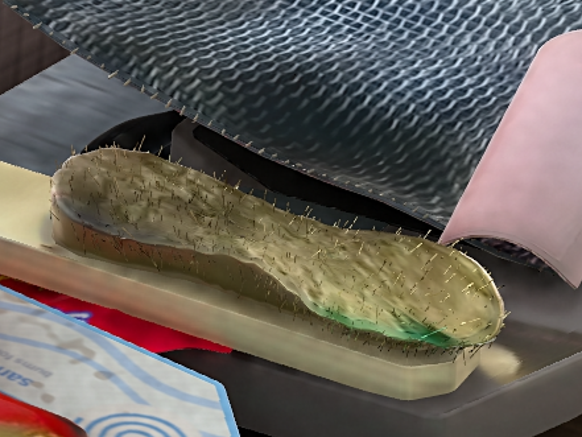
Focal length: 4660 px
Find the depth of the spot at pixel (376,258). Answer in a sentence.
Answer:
From the viewpoint of this photo, the spot at pixel (376,258) is 94.5 cm away.
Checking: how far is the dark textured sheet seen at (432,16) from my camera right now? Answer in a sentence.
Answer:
Looking through the camera, the dark textured sheet seen at (432,16) is about 107.0 cm away.
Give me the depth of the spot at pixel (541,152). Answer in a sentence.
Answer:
The distance between the lens and the spot at pixel (541,152) is 99.8 cm.
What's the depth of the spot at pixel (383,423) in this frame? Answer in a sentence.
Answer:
Measured from the camera, the spot at pixel (383,423) is 93.7 cm away.
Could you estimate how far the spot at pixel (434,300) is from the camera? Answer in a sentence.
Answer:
The camera is separated from the spot at pixel (434,300) by 93.6 cm.
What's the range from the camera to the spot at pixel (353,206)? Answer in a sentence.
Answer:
The camera is separated from the spot at pixel (353,206) by 101.1 cm.
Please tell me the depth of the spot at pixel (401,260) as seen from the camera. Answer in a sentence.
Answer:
The spot at pixel (401,260) sits 94.5 cm from the camera.
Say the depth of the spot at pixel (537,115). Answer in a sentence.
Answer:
The depth of the spot at pixel (537,115) is 101.4 cm.
